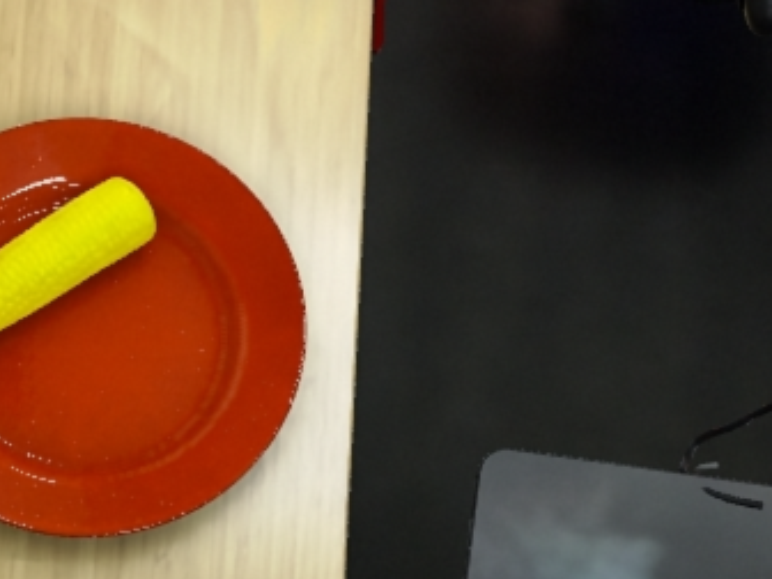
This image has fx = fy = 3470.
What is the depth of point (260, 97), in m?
2.091
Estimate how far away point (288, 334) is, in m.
2.024
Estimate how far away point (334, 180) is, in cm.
207.9
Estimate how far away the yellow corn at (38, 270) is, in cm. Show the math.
Actual size ≈ 4.2 cm
Endpoints: (18, 237), (56, 298)
Apparent size = √((56 - 18)² + (298 - 237)²) = 72 px
Distance = focal length × actual size / apparent size = 3470 × 4.2 / 72 = 202.4 cm
